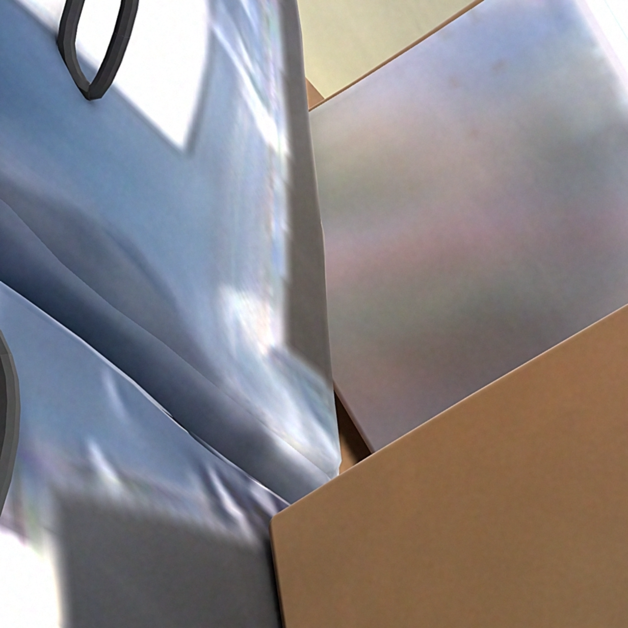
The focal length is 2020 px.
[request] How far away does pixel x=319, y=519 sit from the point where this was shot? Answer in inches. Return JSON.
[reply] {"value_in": 18.1}
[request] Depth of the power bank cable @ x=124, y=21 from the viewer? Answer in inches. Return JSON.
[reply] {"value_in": 19.0}
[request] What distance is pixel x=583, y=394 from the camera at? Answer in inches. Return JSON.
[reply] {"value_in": 16.8}
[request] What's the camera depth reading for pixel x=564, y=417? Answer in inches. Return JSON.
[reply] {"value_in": 16.8}
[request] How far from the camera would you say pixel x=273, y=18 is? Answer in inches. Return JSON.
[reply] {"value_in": 24.4}
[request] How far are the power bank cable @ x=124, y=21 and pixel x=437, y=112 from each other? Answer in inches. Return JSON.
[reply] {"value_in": 6.9}
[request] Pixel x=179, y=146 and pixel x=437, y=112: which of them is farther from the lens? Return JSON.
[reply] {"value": "pixel x=437, y=112"}
